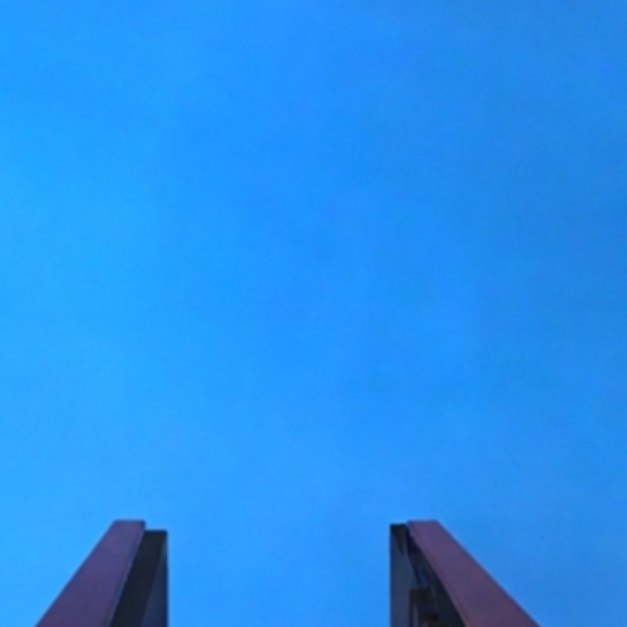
**Judging by depth only, is the spot at pixel column 315, row 610 nearer to the viewer than the spot at pixel column 490, row 176?
A. Yes B. No**
A

**How much distance separates the camera from the spot at pixel column 558, row 176?
A. 26.9 cm B. 54.3 cm**
A

**From the spot at pixel column 273, row 596, how far is the spot at pixel column 558, row 176?
A. 10.2 cm B. 15.0 cm**
B

**The spot at pixel column 273, row 596 — depth?
A. 22.2 cm B. 34.9 cm**
A

**Can you tell if the spot at pixel column 454, row 315 is more than 53 cm away from the camera?
A. No B. Yes**
A

